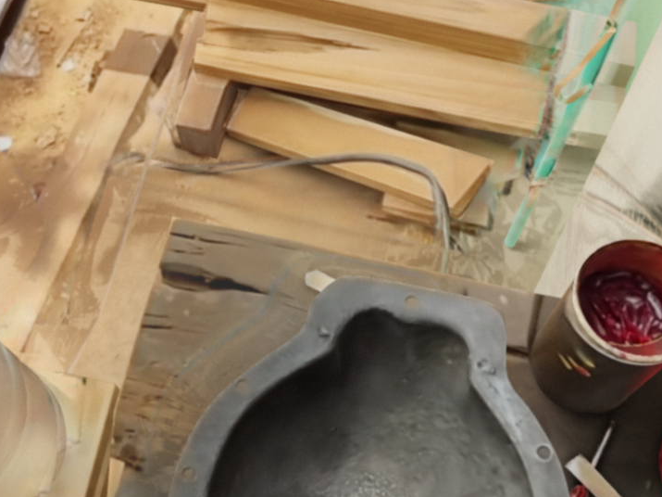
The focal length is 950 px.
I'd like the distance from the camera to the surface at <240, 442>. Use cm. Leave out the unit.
79.7
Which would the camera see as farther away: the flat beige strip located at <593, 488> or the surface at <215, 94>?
surface at <215, 94>
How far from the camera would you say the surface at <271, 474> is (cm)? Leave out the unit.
83.3
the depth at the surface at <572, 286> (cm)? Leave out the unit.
81.0
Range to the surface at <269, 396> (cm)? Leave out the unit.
80.5
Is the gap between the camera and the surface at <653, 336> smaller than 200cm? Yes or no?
Yes
